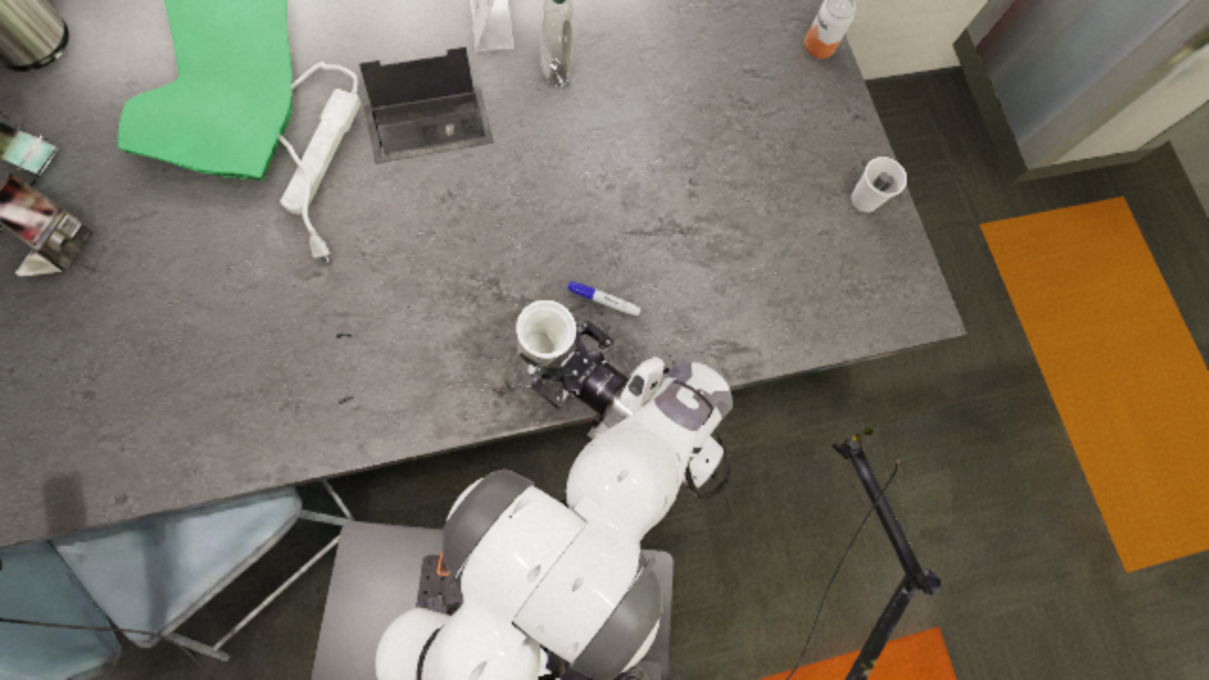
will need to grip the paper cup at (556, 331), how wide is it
About 0.09 metres.
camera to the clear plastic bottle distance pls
About 1.42 metres.
